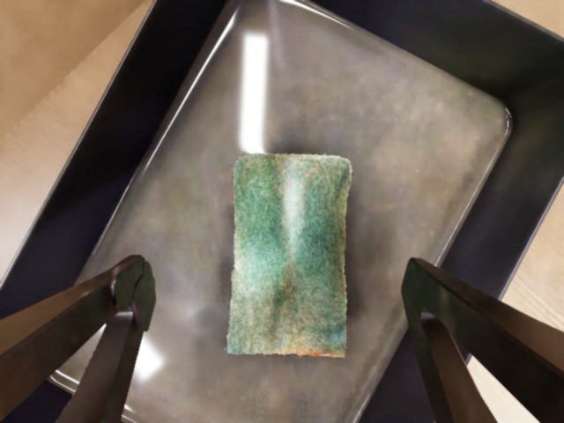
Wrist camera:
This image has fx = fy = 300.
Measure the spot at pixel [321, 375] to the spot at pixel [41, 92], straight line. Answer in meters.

Around 0.218 meters, point to point.

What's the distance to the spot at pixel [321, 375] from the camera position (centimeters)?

Around 16.2 centimeters.

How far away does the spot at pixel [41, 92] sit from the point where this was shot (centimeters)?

Maybe 16.6 centimeters.

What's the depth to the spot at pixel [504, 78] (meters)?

I'd estimate 0.149 meters.

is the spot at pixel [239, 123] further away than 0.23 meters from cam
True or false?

false

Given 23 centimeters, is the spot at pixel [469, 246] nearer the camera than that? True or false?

true

